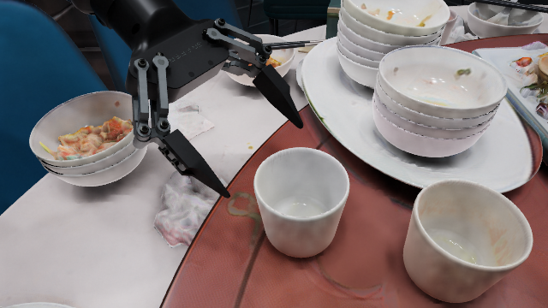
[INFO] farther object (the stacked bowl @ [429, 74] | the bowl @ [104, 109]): the bowl
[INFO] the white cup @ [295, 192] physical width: 2.7 inches
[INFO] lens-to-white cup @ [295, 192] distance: 12.5 inches
